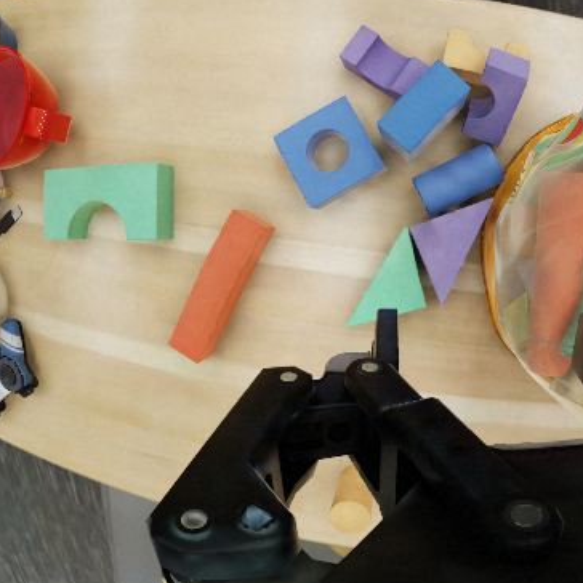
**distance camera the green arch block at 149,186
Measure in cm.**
The depth is 47.0 centimetres.

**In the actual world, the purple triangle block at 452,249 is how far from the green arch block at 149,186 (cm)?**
Estimated: 29.2 centimetres.

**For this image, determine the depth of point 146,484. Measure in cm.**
I'd estimate 56.7 centimetres.

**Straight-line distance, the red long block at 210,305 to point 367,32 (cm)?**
My estimate is 28.8 centimetres.

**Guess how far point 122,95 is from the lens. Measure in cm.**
50.7 centimetres or so.

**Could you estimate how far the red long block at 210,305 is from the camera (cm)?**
The red long block at 210,305 sits about 46.9 centimetres away.

